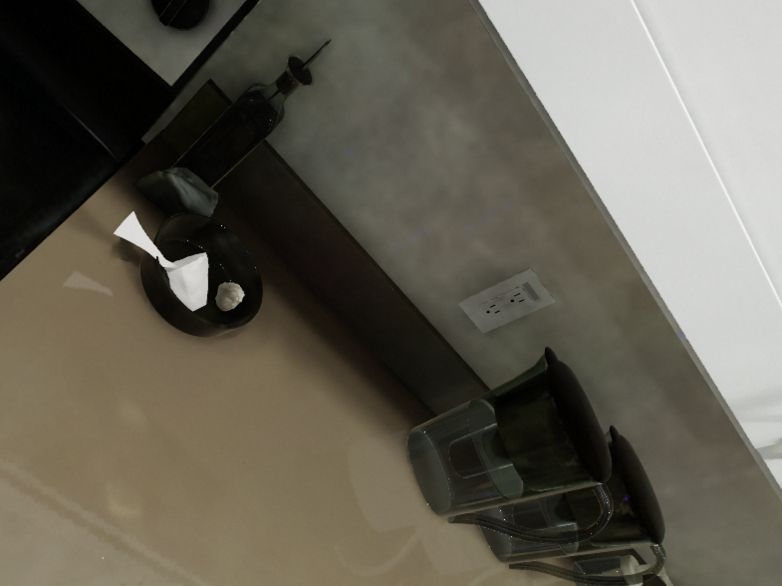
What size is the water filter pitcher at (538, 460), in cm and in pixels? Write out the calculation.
True size ≈ 26.4 cm
Edge pixels: (444, 518), (599, 423)
Size in the image = √((599 - 444)² + (518 - 423)²) = 182 px
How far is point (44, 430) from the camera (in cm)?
50.3
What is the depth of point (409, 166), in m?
0.698
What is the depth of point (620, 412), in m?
0.900
